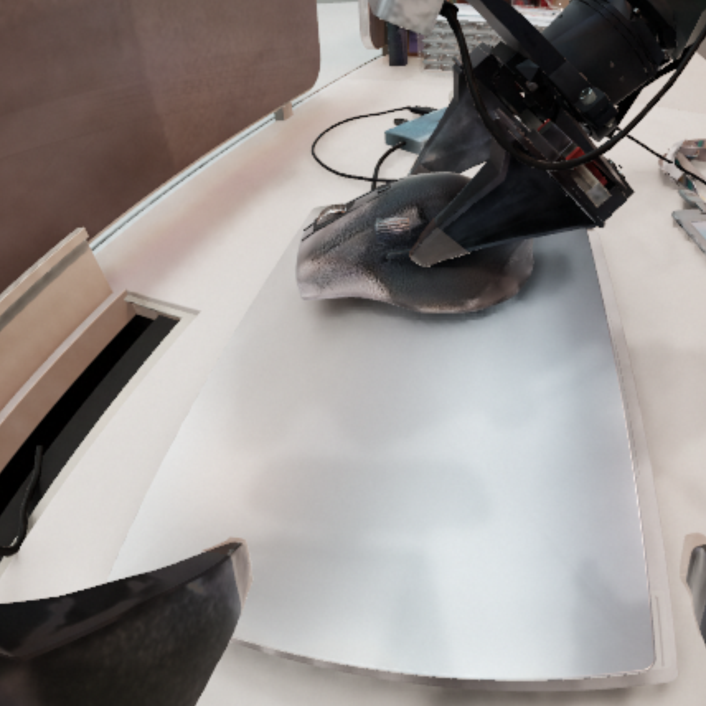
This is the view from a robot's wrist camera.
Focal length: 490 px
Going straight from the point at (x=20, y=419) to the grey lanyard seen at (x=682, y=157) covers 60.5 centimeters.
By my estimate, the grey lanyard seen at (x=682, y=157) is 37.8 centimeters from the camera.
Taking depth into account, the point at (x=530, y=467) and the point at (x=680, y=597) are 9.1 centimeters apart.
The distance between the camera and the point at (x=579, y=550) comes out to 13.4 centimeters.
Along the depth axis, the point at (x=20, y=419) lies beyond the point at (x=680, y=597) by 12.9 centimeters.
